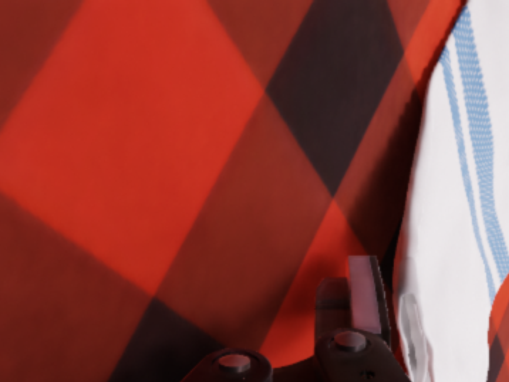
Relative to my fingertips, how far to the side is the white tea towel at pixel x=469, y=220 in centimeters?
right: 2.0
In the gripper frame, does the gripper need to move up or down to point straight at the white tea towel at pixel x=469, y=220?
down
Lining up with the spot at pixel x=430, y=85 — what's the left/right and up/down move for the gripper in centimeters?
left: 0.3, up: 4.1
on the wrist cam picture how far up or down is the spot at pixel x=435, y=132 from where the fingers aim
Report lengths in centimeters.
up: 2.7
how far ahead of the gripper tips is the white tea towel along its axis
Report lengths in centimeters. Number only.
7.7
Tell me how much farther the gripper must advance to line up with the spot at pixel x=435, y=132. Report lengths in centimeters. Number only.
4.0
